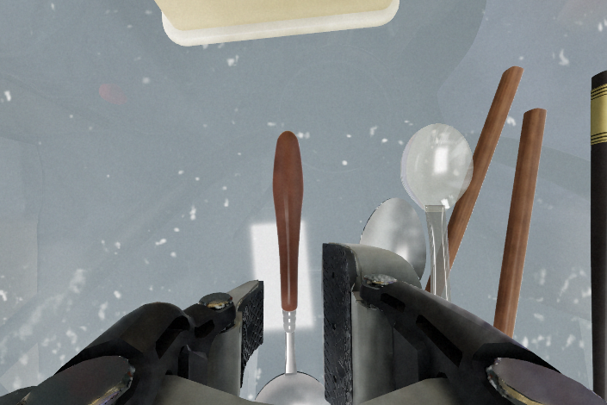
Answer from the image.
end effector aim correction toward the brown handled steel spoon at (x=275, y=392) ... 0.9 cm to the left, 5.3 cm down.
horizontal and vertical fingertip correction for the brown wooden chopstick at (x=512, y=247) ... 11.8 cm to the right, 2.2 cm up.
left/right shift for the spot at (x=535, y=163) ... 13.2 cm to the right.
the clear grey plastic spoon at (x=447, y=156) side-to-side offset relative to the gripper ... 8.5 cm to the right.
side shift to align with the spot at (x=532, y=144) ... 13.1 cm to the right.
